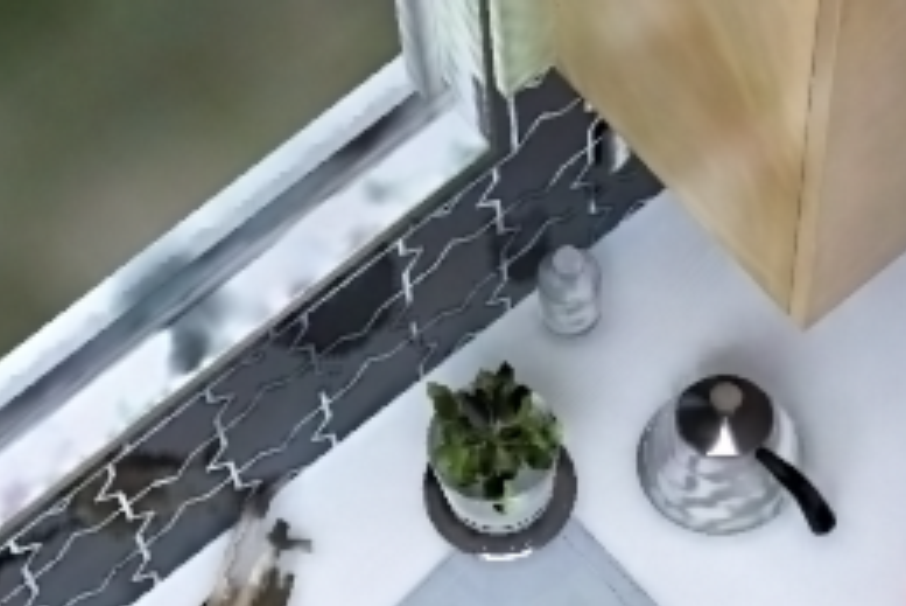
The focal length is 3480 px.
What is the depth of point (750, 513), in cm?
326.5
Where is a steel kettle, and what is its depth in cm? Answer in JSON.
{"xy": [739, 436], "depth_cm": 318.9}
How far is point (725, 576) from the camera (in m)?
3.273
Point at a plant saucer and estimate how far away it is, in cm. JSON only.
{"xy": [442, 509], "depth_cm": 329.2}
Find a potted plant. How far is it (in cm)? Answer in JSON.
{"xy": [505, 492], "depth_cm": 318.0}
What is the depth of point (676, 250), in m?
3.373
